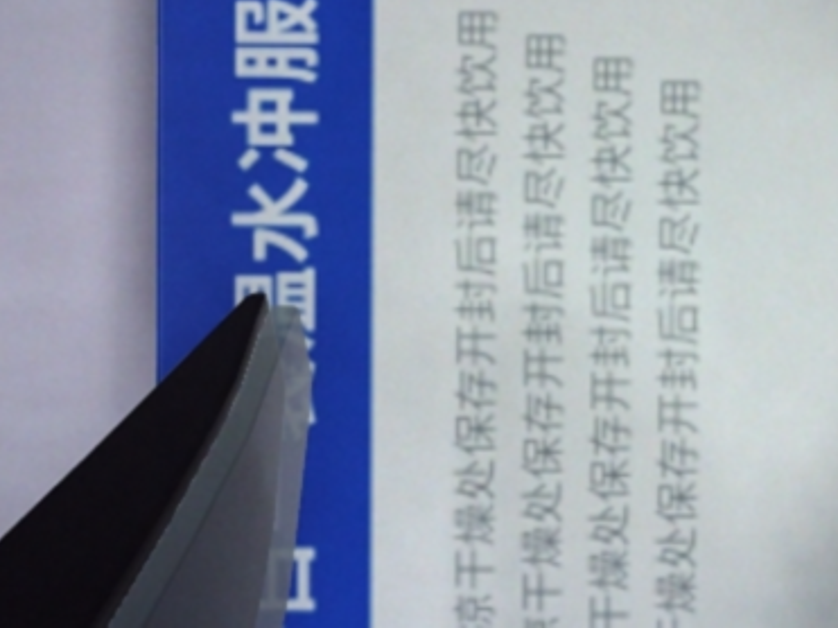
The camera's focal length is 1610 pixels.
The lateral move that lines the hand up with the surface at 324,360 is 31 millimeters to the left.
Straight-line range from the fingertips to the surface at 319,502: 42 millimeters.
Measured along the approach axis, the fingertips are short of the surface at 324,360 by 15 millimeters.
